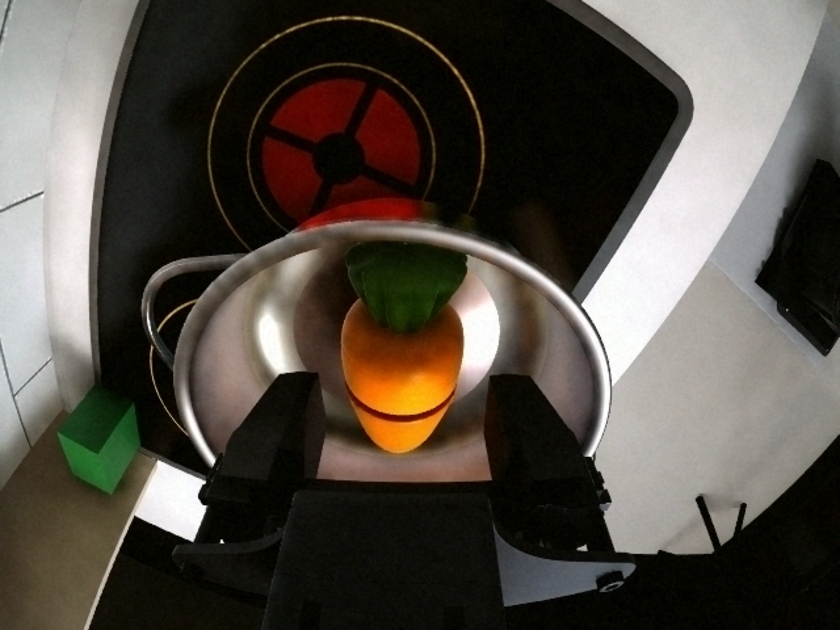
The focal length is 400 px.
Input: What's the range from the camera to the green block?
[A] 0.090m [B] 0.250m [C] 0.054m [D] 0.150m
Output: [D] 0.150m
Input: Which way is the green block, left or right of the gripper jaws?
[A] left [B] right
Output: [A] left
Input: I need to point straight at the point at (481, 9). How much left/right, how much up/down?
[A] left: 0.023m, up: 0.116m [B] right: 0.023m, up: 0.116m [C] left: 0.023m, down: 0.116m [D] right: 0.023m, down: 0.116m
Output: [B] right: 0.023m, up: 0.116m
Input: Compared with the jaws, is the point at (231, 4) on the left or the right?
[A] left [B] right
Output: [A] left
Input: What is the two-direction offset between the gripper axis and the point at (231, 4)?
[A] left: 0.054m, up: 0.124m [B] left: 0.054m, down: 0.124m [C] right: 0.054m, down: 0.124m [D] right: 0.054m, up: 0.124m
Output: [A] left: 0.054m, up: 0.124m
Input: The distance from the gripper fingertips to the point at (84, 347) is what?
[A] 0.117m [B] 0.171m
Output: [B] 0.171m
